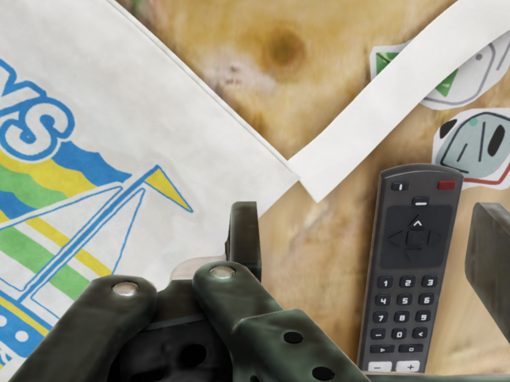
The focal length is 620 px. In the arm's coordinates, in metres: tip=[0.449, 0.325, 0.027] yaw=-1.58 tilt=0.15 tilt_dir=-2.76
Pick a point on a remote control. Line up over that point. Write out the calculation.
Remote control: pixel (391, 294)
Going straight down, the gripper lands at: (301, 83)
Offset right in the picture ≈ 0.048 m
Offset up in the picture ≈ -0.105 m
Picture right, in the arm's axes = (cos(yaw), sin(yaw)) = (cos(-1.58), sin(-1.58)) = (-0.009, -1.000)
Picture up, in the arm's axes = (-sin(yaw), cos(yaw)) = (1.000, -0.009)
Move = offset right × picture right + offset up × picture up = 0.048 × (-0.009, -1.000) + (-0.105) × (1.000, -0.009) = (-0.105, -0.047) m
Target = tip + move = (0.449, 0.325) + (-0.105, -0.047) = (0.344, 0.278) m
Length of the move = √((-0.105)² + (-0.047)²) = 0.115 m
Lined up before the move (within 0.02 m)? 0.115 ≥ 0.02, so no
